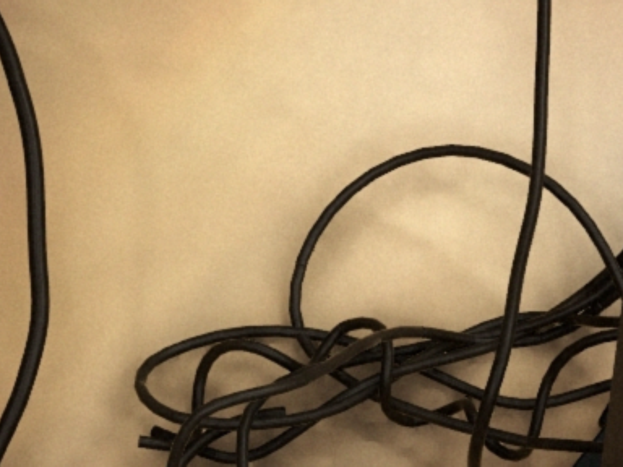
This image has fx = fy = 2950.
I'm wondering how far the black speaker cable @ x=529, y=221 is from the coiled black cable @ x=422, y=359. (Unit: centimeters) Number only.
5.3
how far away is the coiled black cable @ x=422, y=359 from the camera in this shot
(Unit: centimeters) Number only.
66.6
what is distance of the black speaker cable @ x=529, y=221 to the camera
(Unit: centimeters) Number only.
62.9
